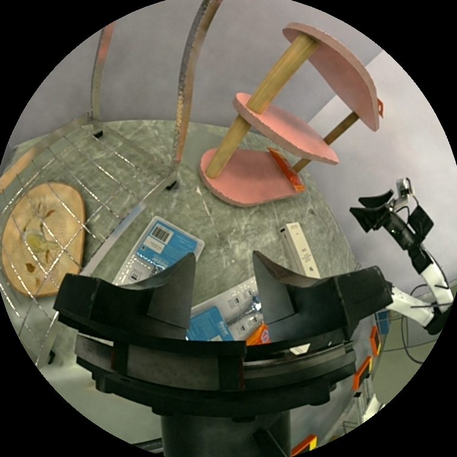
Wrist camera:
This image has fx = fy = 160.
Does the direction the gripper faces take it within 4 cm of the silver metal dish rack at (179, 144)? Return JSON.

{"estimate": false}

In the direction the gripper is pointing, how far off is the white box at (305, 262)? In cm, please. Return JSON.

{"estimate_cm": 8.7}

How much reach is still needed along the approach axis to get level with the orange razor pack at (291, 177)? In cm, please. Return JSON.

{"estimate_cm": 34.5}

